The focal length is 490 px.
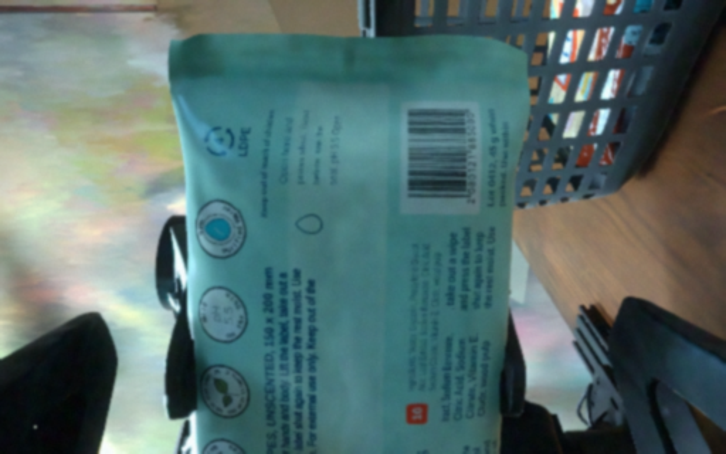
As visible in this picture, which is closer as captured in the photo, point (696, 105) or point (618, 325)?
point (618, 325)

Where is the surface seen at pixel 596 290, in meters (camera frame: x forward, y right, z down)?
(0.605, 0.286, 0.077)

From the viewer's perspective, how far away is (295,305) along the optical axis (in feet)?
0.351

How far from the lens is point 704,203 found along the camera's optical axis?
0.408 m

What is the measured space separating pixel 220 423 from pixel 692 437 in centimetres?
9.3

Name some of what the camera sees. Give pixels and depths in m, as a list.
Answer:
- light teal tissue pack (316, 145): 0.104 m
- grey plastic basket (689, 26): 0.370 m

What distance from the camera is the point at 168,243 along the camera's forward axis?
0.858 ft

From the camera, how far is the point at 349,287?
0.105 m

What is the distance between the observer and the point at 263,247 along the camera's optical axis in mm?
106

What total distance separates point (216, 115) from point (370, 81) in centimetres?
3.5

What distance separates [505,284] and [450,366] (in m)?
0.022

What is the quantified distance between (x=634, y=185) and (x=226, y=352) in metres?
0.513

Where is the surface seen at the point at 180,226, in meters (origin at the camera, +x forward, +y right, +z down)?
(0.174, -0.064, 0.000)

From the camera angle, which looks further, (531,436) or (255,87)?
(531,436)

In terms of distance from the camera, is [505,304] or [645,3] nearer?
[505,304]

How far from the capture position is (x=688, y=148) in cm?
42.5

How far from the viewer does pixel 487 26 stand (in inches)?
13.81

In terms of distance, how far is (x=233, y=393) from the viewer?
112 mm
